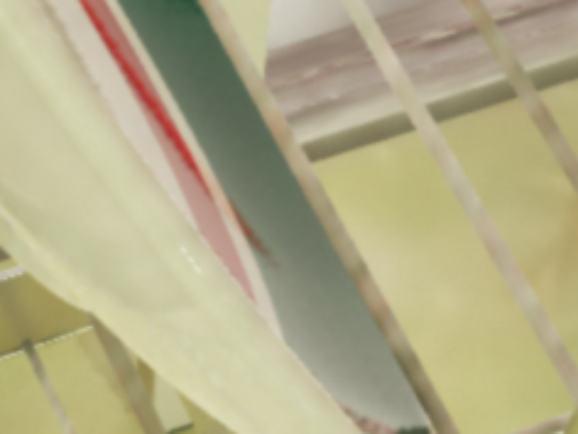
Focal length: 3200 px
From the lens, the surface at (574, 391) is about 407 mm away.
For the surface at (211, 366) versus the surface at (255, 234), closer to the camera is the surface at (211, 366).
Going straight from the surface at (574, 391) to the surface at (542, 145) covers 371 mm.
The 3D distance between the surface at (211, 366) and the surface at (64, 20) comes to 119 mm.
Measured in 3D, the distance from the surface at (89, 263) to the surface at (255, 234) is 111 mm.
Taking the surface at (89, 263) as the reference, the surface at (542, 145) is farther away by 511 mm.
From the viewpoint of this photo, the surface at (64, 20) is 380 mm away.
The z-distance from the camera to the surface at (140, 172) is 248 mm.
